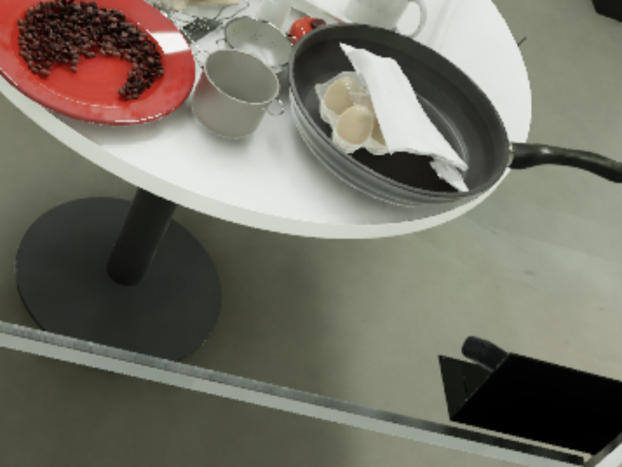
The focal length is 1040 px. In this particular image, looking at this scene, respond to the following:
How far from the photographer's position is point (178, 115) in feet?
4.042

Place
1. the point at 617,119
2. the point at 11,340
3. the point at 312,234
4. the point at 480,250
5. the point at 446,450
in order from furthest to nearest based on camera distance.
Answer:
the point at 617,119, the point at 480,250, the point at 446,450, the point at 312,234, the point at 11,340

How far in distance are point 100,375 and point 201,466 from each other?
23.7 cm

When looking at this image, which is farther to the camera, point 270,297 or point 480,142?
point 270,297

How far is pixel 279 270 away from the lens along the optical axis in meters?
2.155

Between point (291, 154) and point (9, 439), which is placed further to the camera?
point (9, 439)

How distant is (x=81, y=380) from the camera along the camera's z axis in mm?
1800

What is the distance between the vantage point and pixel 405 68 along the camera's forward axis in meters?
1.449

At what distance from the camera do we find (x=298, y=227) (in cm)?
120.9

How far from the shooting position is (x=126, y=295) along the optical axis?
1.915 m

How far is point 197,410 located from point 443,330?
0.623 m

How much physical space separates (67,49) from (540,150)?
620 millimetres

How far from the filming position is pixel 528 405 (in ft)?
4.119

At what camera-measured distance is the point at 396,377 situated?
2095mm

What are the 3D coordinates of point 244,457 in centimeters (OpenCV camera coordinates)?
(-11.6, 39.2, 183.4)

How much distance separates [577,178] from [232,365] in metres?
1.282

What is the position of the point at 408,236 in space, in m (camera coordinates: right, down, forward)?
(0.223, 0.006, 2.387)
